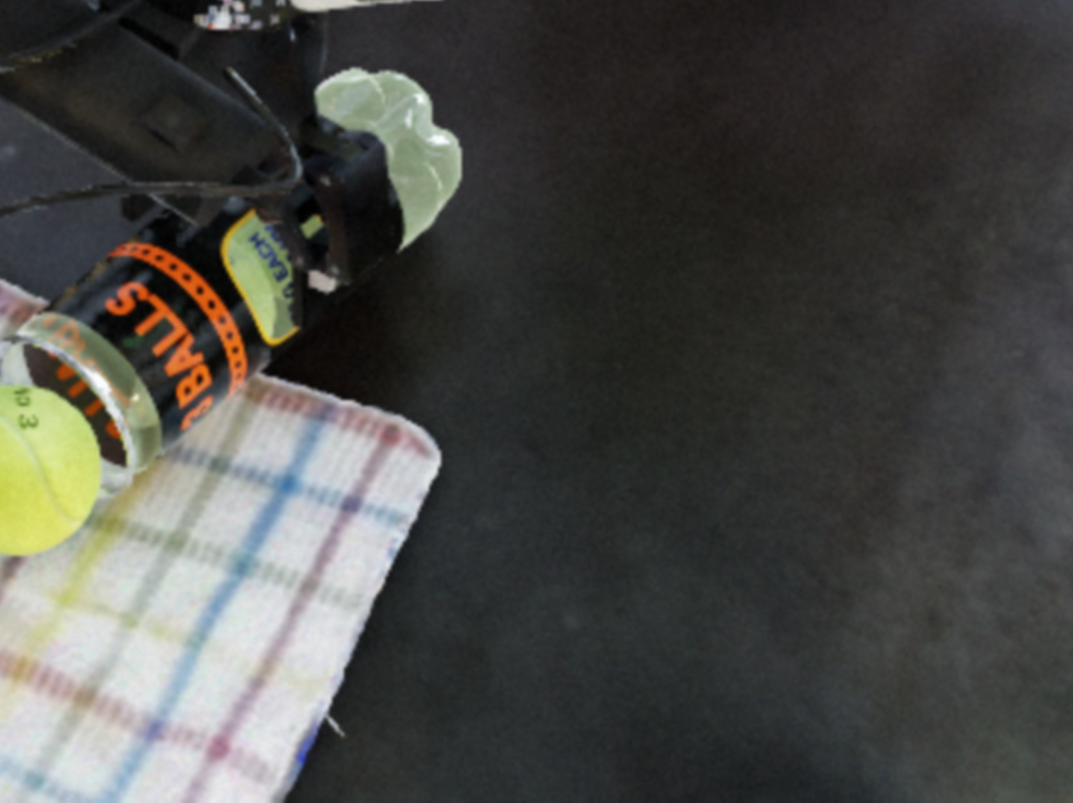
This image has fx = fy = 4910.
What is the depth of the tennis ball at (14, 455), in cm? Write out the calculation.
Actual size ≈ 6.6 cm
Edge pixels: (14, 385), (14, 555)
Size in pixels = 555 − 385 = 170 px
Distance = focal length × actual size / size in pixels = 4910 × 6.6 / 170 = 190.6 cm
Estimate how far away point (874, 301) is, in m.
2.047
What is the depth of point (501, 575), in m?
1.947
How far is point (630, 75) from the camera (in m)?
2.135
